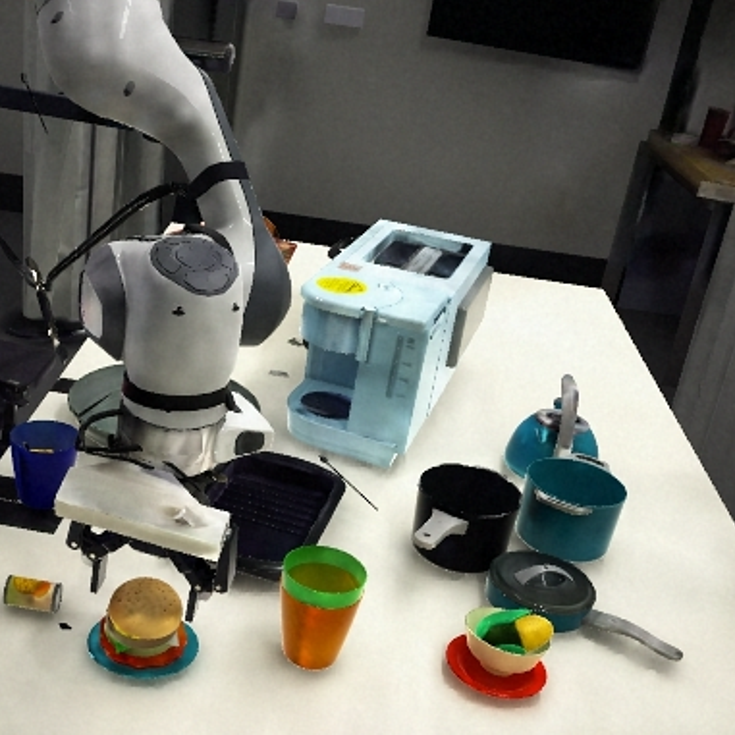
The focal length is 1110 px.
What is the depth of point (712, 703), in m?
1.067
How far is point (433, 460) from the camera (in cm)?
146.8
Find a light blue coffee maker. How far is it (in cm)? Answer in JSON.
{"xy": [396, 350], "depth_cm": 135.8}
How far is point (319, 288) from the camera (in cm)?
140.8
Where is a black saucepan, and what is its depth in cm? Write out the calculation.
Position in the image: (456, 539)
Opposite edges: (414, 510), (513, 526)
Size in pixels = √((513 − 414)² + (526 − 510)²) = 100 px
Real size ≈ 10.8 cm
Depth = focal length × real size ÷ size in pixels = 1110 × 10.8 ÷ 100 = 119.9 cm
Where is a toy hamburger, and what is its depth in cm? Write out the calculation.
Position in the image: (149, 598)
Opposite edges: (108, 607), (182, 607)
Size in pixels = 182 − 108 = 74 px
Real size ≈ 6.6 cm
Depth = focal length × real size ÷ size in pixels = 1110 × 6.6 ÷ 74 = 99.0 cm
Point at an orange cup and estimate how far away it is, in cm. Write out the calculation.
Position in the image: (317, 626)
Opposite edges: (279, 618), (348, 631)
Size in pixels = √((348 − 279)² + (631 − 618)²) = 70 px
Real size ≈ 6.5 cm
Depth = focal length × real size ÷ size in pixels = 1110 × 6.5 ÷ 70 = 103.1 cm
